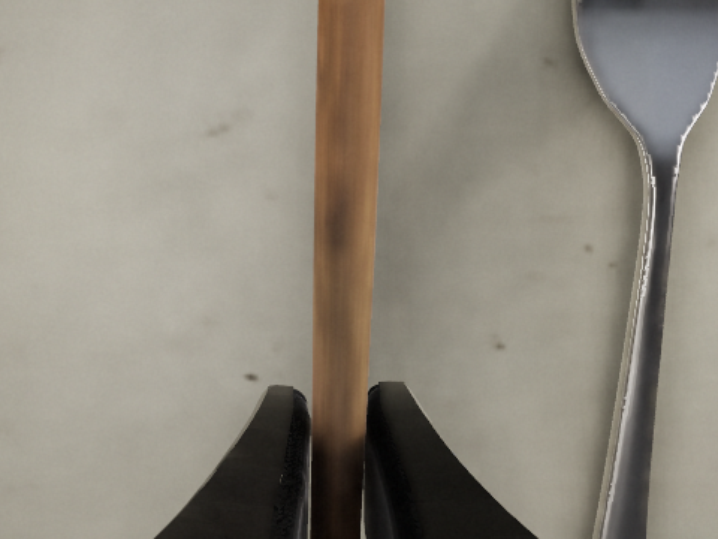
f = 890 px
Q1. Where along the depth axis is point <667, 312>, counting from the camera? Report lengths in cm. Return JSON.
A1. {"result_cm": 14.9}

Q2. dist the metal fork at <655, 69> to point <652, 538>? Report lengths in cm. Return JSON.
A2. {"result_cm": 8.2}

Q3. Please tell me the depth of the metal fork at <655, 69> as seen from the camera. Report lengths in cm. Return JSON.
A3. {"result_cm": 13.3}

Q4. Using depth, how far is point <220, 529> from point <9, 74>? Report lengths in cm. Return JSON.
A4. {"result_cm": 8.6}

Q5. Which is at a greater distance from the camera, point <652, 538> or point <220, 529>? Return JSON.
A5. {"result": "point <652, 538>"}

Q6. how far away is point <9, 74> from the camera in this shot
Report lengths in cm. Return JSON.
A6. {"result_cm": 13.7}

